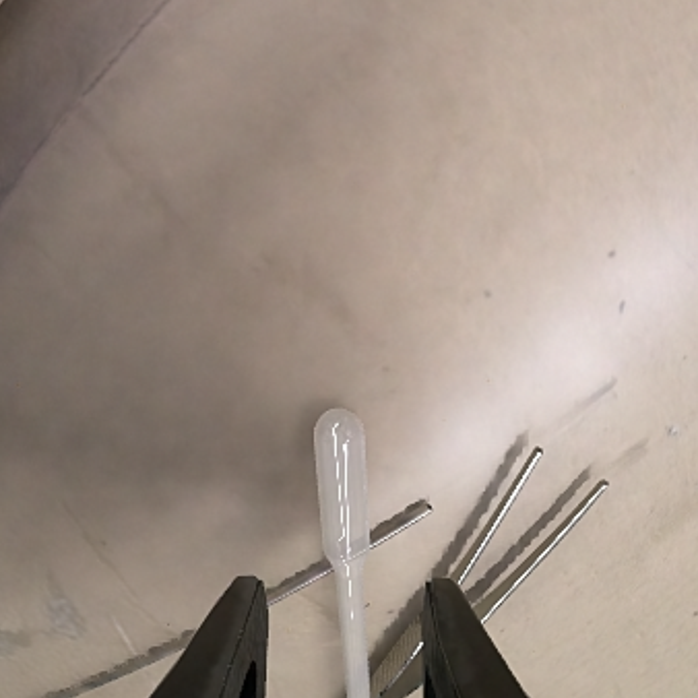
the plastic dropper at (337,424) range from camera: 115 mm
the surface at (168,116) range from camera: 105 mm
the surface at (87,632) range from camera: 147 mm
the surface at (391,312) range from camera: 117 mm
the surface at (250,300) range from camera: 116 mm
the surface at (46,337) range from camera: 119 mm
